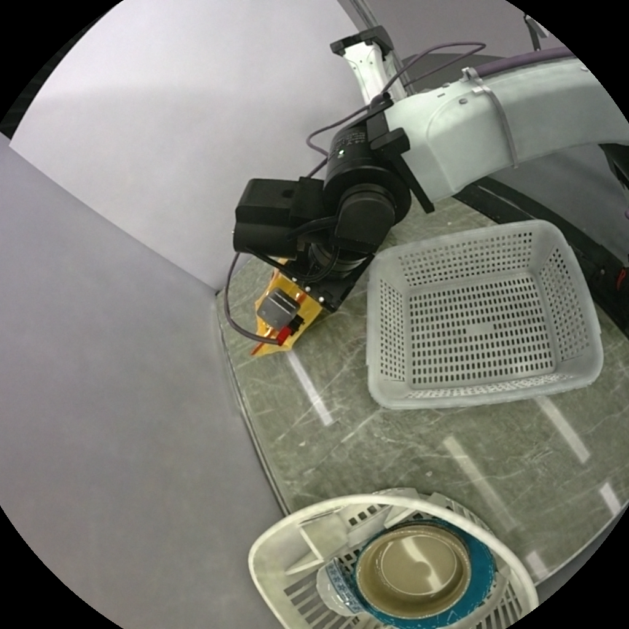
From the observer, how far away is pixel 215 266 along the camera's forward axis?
834 millimetres

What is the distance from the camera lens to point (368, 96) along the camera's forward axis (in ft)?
1.059

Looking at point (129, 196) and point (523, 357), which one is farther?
point (129, 196)

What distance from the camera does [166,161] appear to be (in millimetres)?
531

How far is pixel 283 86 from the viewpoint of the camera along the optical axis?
521mm

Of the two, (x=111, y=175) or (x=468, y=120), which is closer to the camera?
(x=468, y=120)

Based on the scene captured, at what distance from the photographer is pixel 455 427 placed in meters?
0.339

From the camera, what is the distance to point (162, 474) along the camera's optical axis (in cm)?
29.5

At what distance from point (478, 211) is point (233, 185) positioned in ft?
2.206

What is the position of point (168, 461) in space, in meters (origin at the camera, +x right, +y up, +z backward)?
(-0.243, -0.244, -0.325)

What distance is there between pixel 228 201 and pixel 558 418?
94.3cm

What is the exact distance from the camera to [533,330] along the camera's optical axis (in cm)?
31.5

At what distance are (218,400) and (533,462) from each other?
64.8 centimetres

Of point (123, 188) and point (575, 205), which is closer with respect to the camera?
point (575, 205)

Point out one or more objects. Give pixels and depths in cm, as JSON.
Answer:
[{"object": "white plastic dish drainer", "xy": [304, 548], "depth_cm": 32.5}, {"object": "white plastic basket", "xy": [398, 392], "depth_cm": 35.7}]

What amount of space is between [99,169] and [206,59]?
0.420 meters

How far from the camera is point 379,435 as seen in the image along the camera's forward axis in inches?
15.80

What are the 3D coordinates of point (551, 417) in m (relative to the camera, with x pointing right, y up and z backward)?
(0.373, -0.162, -0.251)
